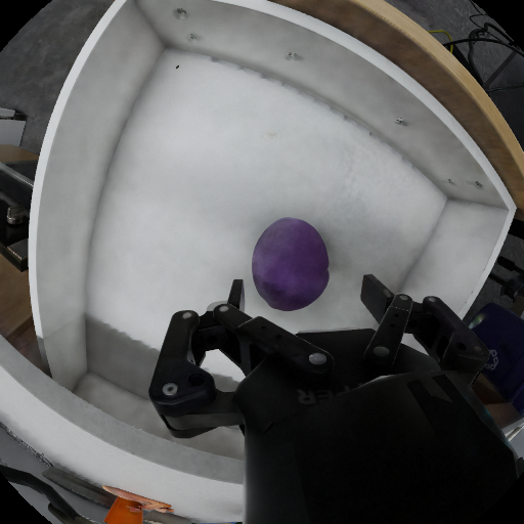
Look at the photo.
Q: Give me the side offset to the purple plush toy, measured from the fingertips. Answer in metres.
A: left: 0.002 meters
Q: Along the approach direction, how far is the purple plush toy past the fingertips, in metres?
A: 0.007 meters
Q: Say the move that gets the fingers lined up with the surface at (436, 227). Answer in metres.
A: right: 0.182 meters, then up: 0.036 meters
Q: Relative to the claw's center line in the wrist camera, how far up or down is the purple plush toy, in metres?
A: up: 0.019 meters
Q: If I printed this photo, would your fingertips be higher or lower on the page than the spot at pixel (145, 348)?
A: higher
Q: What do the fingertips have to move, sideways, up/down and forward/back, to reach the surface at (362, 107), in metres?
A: right: 0.057 meters, then up: 0.144 meters, then forward: 0.032 meters
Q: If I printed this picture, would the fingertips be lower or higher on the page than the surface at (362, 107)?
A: lower
